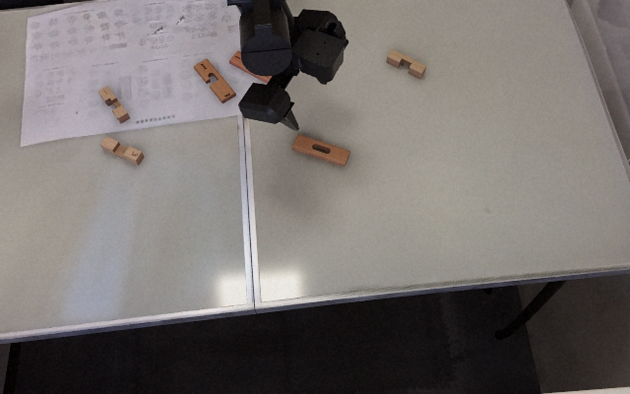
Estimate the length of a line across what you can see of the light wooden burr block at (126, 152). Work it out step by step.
Actual size ≈ 7.1 cm
Edge pixels: (101, 141), (142, 159)
Size in the image = √((142 − 101)² + (159 − 141)²) = 45 px
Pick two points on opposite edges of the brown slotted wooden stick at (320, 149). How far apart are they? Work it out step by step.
Actual size ≈ 9.0 cm
Edge pixels: (295, 141), (348, 159)
Size in the image = √((348 − 295)² + (159 − 141)²) = 56 px
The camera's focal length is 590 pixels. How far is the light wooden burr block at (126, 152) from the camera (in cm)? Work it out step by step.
Depth = focal length × actual size / size in the image = 590 × 7.1 / 45 = 93.1 cm
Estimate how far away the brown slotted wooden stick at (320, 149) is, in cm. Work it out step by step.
Depth = focal length × actual size / size in the image = 590 × 9.0 / 56 = 94.8 cm
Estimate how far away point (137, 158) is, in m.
0.92
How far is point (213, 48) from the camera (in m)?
1.03
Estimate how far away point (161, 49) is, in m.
1.03
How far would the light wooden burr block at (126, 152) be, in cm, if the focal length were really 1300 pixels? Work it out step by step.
Depth = focal length × actual size / size in the image = 1300 × 7.1 / 45 = 205.1 cm
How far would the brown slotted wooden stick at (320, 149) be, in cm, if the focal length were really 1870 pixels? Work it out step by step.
Depth = focal length × actual size / size in the image = 1870 × 9.0 / 56 = 300.5 cm
